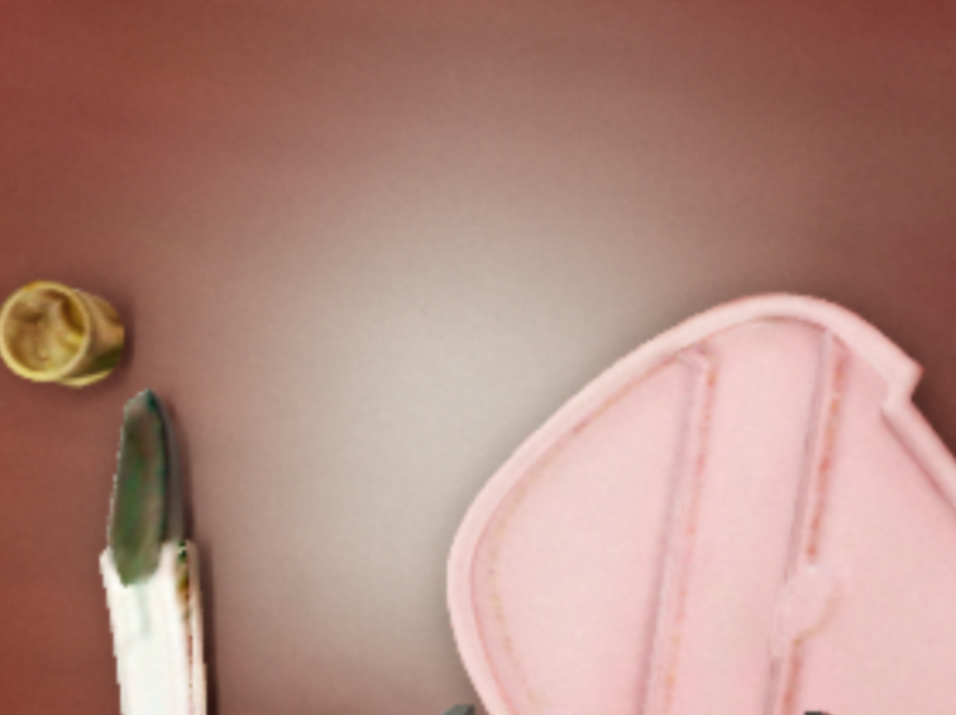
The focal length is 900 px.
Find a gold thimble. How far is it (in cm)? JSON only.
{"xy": [56, 348], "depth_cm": 20.3}
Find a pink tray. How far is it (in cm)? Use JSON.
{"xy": [634, 565], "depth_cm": 19.3}
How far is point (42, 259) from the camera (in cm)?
20.6
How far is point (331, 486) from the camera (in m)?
0.200
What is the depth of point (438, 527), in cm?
19.9
